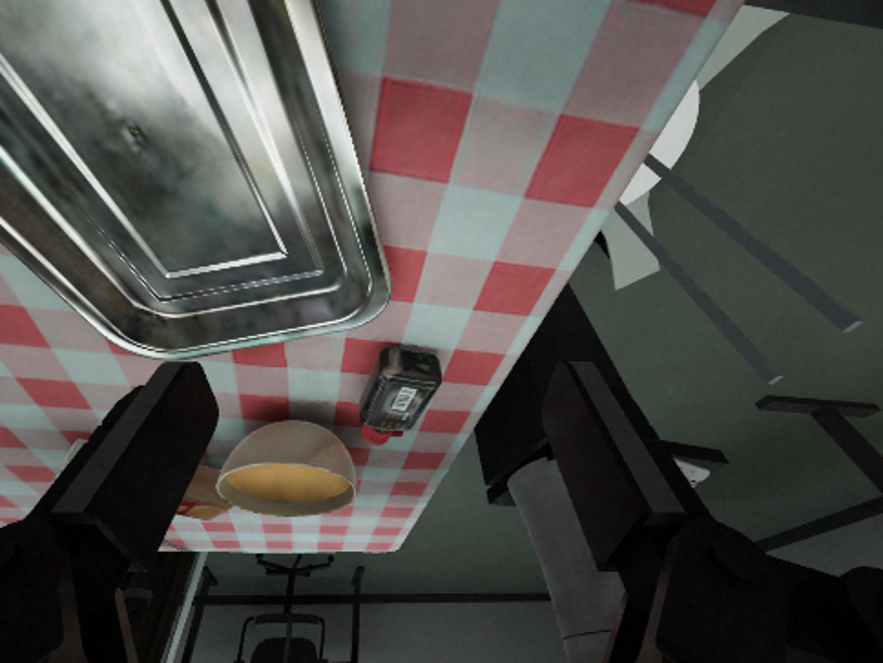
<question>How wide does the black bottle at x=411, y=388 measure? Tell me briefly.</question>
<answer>4.7 centimetres, roughly.</answer>
